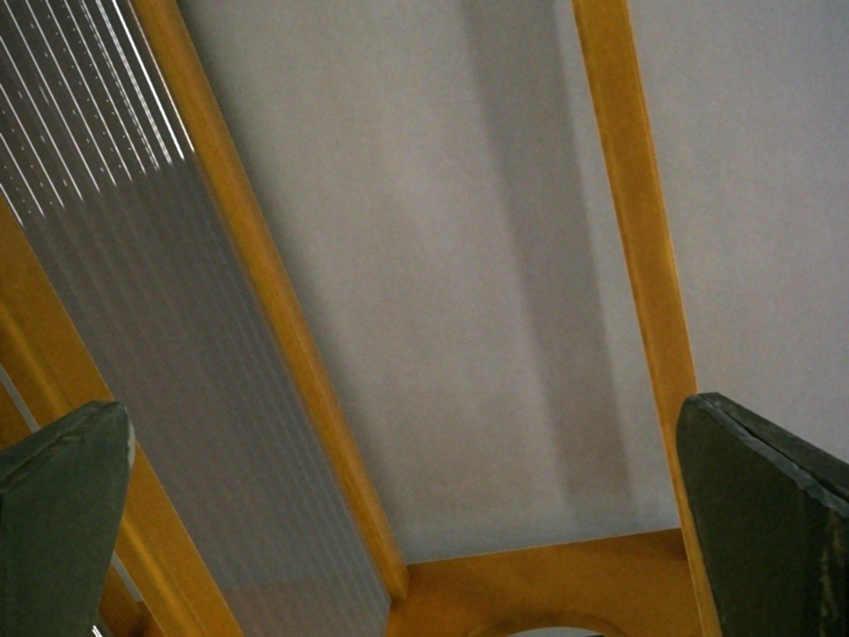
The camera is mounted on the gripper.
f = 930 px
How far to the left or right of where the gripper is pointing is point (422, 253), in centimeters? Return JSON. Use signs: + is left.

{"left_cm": -0.4}

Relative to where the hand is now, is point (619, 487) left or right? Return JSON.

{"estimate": "right"}

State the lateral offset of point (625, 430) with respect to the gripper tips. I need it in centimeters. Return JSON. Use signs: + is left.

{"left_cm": -9.0}

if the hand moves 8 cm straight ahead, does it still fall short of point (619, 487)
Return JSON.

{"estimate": true}

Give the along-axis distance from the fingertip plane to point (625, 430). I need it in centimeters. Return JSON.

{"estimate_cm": 12.7}

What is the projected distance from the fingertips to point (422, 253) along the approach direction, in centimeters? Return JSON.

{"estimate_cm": 16.2}

